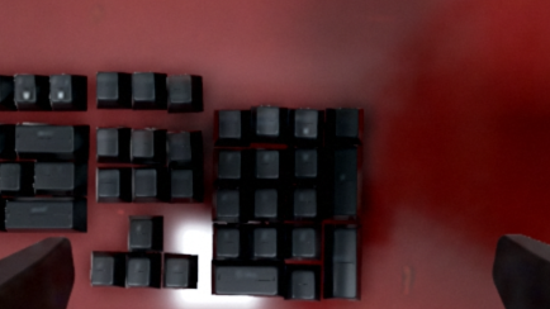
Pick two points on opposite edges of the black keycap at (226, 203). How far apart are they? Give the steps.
Actual size ≈ 1.8 cm
Opposite edges: (211, 203), (248, 203)
Size in the image = 248 − 211 = 37 px
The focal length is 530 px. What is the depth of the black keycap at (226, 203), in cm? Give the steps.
Distance from the camera = focal length × actual size / size in the image = 530 × 1.8 / 37 = 25.8 cm
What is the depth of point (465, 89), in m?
0.256
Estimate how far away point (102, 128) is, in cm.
26.0
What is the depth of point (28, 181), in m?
0.271
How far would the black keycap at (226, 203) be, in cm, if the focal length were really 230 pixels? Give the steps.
Distance from the camera = focal length × actual size / size in the image = 230 × 1.8 / 37 = 11.2 cm
